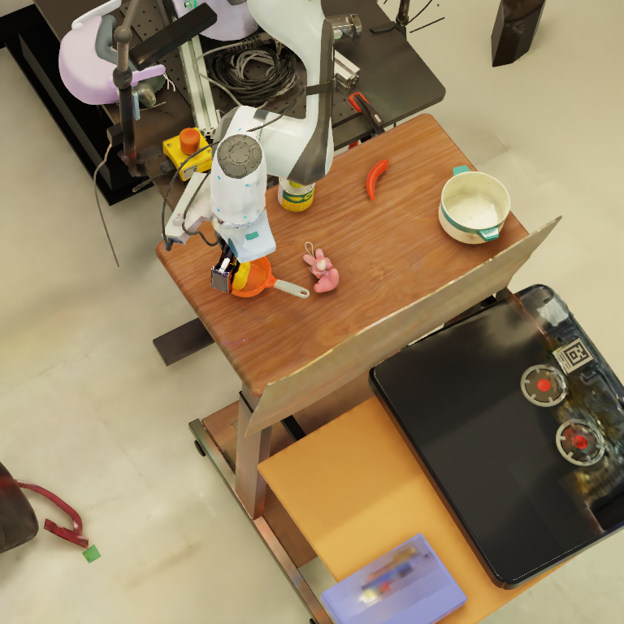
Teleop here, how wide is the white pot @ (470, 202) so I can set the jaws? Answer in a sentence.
To fit around the white pot @ (470, 202), the fingers should spread 0.4 feet.
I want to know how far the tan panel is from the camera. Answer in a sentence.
The range from the camera to the tan panel is 7.9 feet.
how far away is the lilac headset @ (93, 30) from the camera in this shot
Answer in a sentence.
Along the camera's viewing axis, the lilac headset @ (93, 30) is 8.8 feet out.
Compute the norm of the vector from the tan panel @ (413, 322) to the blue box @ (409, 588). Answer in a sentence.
In the real scene, the tan panel @ (413, 322) and the blue box @ (409, 588) are separated by 1.5 feet, point to point.
